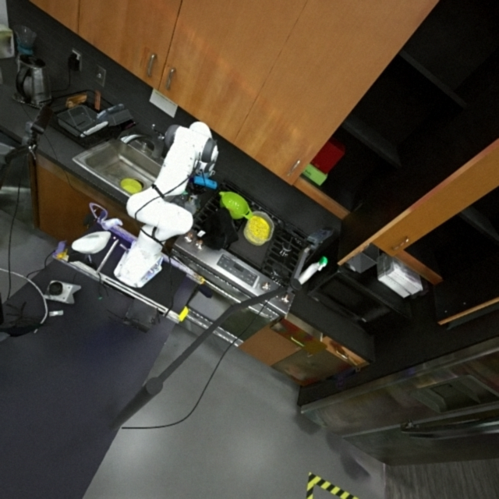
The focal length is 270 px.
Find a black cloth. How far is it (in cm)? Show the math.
Location: (224, 235)
Endpoints: (196, 237), (233, 224)
Apparent size = √((233 − 196)² + (237 − 224)²) = 39 px
Real size ≈ 22.2 cm
Distance = focal length × real size / apparent size = 270 × 22.2 / 39 = 153.7 cm
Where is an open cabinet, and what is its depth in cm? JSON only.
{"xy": [483, 119], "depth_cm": 94.6}
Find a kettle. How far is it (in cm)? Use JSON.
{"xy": [30, 85], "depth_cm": 153.5}
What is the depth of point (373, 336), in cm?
190.6
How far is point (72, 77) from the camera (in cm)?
182.1
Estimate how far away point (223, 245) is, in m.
1.527
